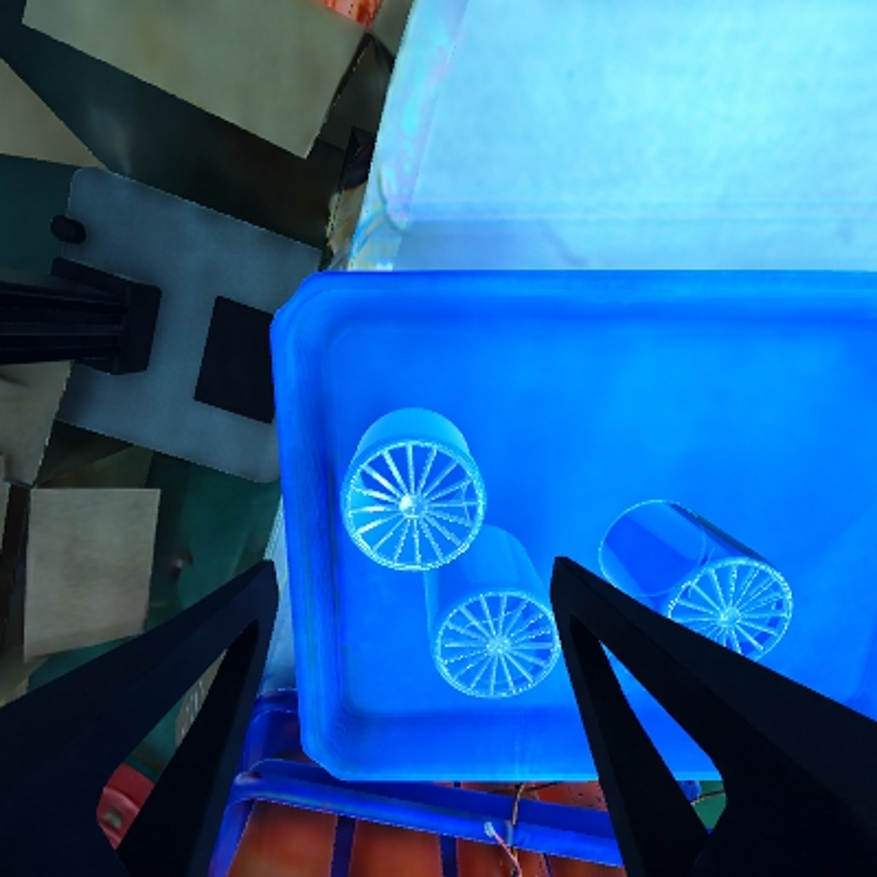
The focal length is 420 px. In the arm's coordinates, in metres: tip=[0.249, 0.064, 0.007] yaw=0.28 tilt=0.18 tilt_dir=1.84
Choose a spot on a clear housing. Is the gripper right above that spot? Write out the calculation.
Clear housing: pixel (647, 568)
Spot straight below the gripper: (414, 515)
Gap right in the picture ≈ 0.100 m
Gap up in the picture ≈ -0.033 m
Picture right, in the arm's axes = (cos(yaw), sin(yaw)) = (cos(0.28), sin(0.28)) = (0.961, 0.276)
Picture up, in the arm's axes = (-sin(yaw), cos(yaw)) = (-0.276, 0.961)
Move = gap right * picture right + gap up * picture up = 0.100 * (0.961, 0.276) + (-0.033) * (-0.276, 0.961) = (0.105, -0.004) m
New position = tip + move = (0.249, 0.064) + (0.105, -0.004) = (0.354, 0.060) m
Length of the move = sqrt(0.105^2 + (-0.004)^2) = 0.105 m
Lined up (within 0.02 m)? 0.105 >= 0.02, so no
